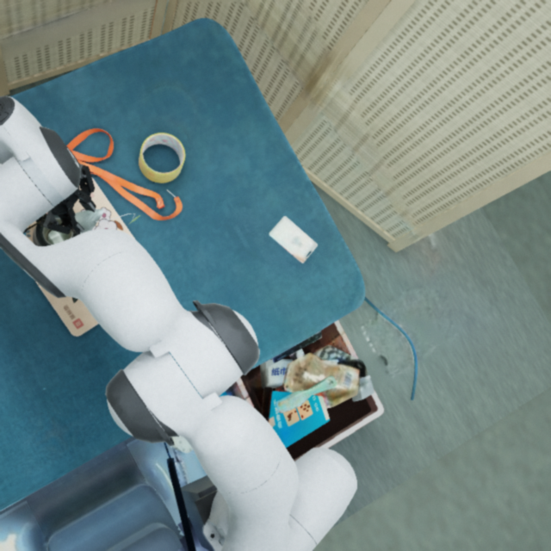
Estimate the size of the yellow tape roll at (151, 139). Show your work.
Physical size ≈ 10.1 cm
Edge pixels: (153, 181), (169, 134)
Apparent size = √((169 - 153)² + (181 - 134)²) = 50 px
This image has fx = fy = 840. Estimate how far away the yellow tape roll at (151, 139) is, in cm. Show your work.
Distance from the camera = focal length × physical size / apparent size = 840 × 10.1 / 50 = 169.7 cm
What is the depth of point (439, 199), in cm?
222.4
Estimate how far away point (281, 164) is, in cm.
181.1
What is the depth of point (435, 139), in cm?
201.6
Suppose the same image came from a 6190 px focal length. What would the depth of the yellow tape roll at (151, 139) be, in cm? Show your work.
Distance from the camera = focal length × physical size / apparent size = 6190 × 10.1 / 50 = 1250.4 cm
